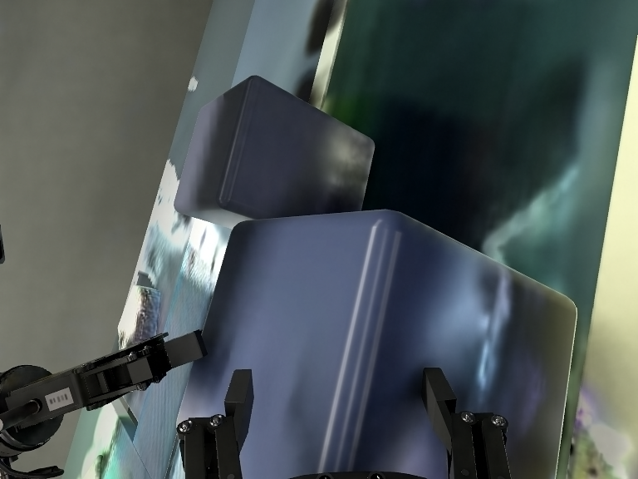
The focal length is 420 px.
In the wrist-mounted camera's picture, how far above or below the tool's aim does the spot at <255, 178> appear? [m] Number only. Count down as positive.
-0.025
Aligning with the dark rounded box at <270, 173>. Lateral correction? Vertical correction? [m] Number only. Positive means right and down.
-0.053, -0.028
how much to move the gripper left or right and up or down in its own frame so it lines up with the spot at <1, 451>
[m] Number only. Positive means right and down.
-0.214, +0.106
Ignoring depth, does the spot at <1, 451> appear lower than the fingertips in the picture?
yes
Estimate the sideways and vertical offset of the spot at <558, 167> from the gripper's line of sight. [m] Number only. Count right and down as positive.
+0.198, -0.053
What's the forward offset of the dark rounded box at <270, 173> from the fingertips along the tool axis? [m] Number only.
0.303
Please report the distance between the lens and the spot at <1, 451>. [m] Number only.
0.274
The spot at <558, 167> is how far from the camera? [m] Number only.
0.352
